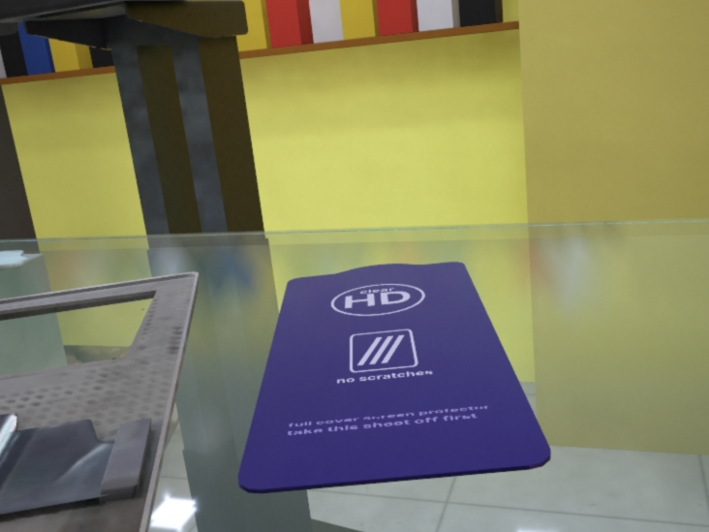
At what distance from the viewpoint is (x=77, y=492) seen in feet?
0.526

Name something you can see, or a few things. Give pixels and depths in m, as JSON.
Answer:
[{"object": "purple screen guard card", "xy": [418, 363], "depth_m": 0.221}]

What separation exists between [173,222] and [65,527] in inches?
32.83

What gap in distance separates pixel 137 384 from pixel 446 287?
0.397ft

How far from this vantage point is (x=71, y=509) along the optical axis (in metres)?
0.158

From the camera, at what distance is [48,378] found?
0.227m

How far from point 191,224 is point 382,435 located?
0.839 meters

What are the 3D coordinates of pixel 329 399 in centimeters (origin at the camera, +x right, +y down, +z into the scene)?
(-0.7, 3.6, 20.5)

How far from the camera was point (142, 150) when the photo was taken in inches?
36.83

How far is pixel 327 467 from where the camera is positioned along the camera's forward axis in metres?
0.172

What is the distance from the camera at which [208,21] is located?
844 millimetres

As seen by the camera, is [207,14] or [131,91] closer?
[207,14]

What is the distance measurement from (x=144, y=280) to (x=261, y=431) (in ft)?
0.465

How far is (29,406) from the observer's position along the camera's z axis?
0.686 ft

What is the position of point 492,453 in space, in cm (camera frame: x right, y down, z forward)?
(3.1, 4.2, 17.0)

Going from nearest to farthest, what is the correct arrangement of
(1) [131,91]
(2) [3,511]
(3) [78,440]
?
1. (2) [3,511]
2. (3) [78,440]
3. (1) [131,91]

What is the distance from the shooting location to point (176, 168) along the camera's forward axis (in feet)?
3.151

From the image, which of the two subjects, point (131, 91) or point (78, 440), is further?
point (131, 91)
